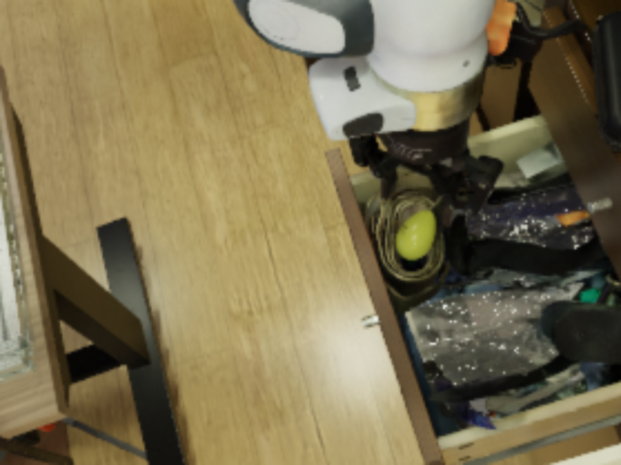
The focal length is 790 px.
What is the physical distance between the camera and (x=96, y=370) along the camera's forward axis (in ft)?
5.465

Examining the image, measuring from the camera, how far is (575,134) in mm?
731

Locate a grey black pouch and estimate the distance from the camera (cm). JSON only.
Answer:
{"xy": [595, 334], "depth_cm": 74.6}

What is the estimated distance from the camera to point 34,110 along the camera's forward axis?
6.977 ft

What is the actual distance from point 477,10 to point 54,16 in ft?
6.496

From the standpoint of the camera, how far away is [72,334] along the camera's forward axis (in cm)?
185.1

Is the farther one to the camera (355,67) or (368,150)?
(368,150)

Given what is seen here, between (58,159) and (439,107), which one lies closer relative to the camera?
(439,107)

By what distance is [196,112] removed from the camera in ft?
6.696

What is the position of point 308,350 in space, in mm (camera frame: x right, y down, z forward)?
(-5, 261, 1745)

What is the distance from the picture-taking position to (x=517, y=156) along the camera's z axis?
88.5 cm

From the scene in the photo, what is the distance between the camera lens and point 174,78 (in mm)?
2093

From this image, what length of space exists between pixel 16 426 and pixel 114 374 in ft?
2.602

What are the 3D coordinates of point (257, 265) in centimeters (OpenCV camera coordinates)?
(-12.4, 7.8, 184.5)

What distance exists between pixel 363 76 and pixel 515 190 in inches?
10.99

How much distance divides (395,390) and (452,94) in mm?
1202

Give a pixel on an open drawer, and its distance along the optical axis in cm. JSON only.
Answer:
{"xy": [352, 196], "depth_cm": 81.1}

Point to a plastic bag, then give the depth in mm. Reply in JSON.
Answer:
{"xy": [533, 301], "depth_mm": 802}

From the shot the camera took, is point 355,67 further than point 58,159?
No

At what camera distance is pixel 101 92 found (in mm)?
2114
